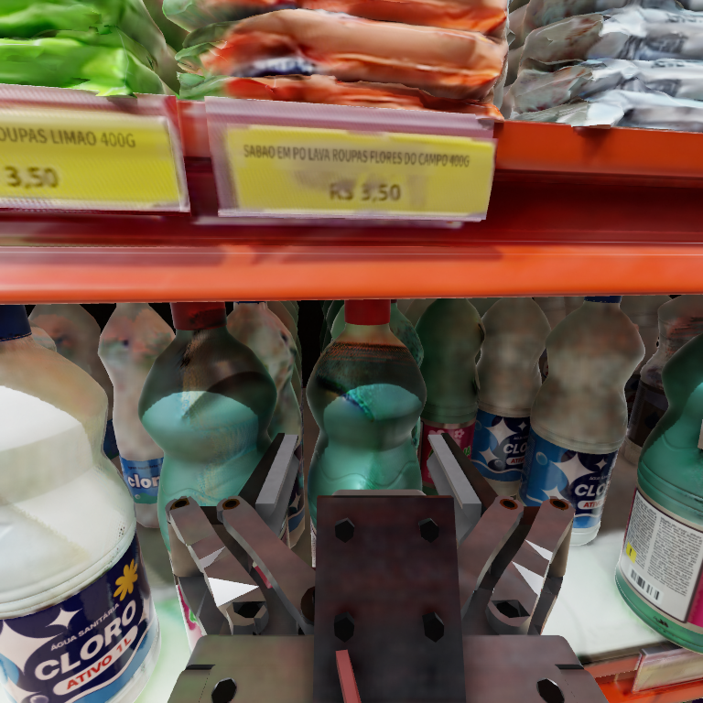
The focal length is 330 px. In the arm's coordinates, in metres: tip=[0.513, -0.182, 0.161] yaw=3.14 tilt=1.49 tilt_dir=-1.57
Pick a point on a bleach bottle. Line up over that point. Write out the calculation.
Bleach bottle: pixel (576, 456)
Going straight down, the gripper lands at: (359, 635)
Offset right in the picture: about 0.199 m
Offset up in the picture: about 0.084 m
Picture right, in the arm's axes = (cos(yaw), sin(yaw)) = (cos(3.14), sin(3.14)) = (-1.000, 0.002)
Picture up, in the arm's axes = (-sin(yaw), cos(yaw)) = (-0.002, -1.000)
Move = offset right * picture right + offset up * picture up = 0.199 * (-1.000, 0.002) + 0.084 * (-0.002, -1.000) = (-0.199, -0.084) m
New position = tip + move = (0.513, -0.182) + (-0.199, -0.084) = (0.314, -0.266) m
Distance to move = sqrt((-0.199)^2 + (-0.084)^2) = 0.216 m
Lined up already (within 0.02 m)? 0.216 >= 0.02, so no
